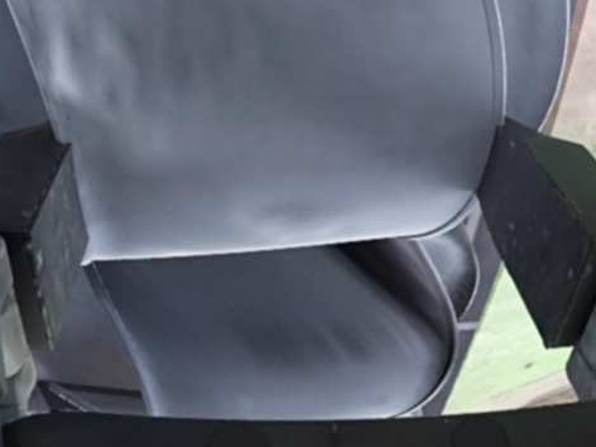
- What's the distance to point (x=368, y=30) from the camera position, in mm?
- Looking through the camera, point (x=368, y=30) is about 96 millimetres away.
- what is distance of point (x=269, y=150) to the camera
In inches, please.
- The distance between the lens and point (x=269, y=150) is 4.0 inches.
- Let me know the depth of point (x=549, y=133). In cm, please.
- In this image, the depth of point (x=549, y=133) is roughly 22.3 centimetres.
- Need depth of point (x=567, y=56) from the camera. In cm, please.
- In camera coordinates, point (x=567, y=56) has a depth of 20.7 centimetres.
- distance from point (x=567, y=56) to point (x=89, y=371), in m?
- A straight line from point (x=567, y=56) to point (x=89, y=371) would be 0.211 metres long.
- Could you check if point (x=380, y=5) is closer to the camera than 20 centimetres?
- Yes
